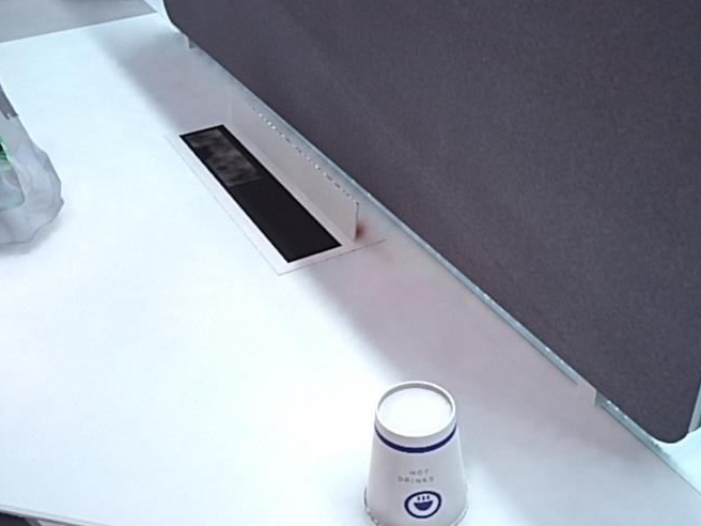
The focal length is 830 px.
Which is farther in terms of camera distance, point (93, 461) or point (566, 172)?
point (93, 461)

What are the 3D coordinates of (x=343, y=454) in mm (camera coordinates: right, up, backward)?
(-5, -148, -634)

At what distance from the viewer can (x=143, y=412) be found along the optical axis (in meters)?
0.69

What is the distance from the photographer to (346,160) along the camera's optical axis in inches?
37.67

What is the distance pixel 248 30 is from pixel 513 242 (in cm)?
57.6

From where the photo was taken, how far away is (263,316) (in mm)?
786

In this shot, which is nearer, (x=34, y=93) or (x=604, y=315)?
(x=604, y=315)

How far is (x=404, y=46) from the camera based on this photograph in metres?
0.76

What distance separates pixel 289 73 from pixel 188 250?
0.28m

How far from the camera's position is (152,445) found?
65.5 centimetres

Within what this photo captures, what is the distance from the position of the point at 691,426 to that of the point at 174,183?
669 mm

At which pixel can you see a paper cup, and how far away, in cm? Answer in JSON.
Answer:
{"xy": [416, 427], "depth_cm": 53.7}

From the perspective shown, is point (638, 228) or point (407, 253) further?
point (407, 253)

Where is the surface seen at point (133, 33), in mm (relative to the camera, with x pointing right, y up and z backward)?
(-372, 392, -1476)

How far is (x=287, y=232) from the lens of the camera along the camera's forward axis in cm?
90.6

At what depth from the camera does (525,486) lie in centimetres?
59.7

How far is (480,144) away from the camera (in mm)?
695

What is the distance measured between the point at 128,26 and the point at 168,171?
1.905 feet
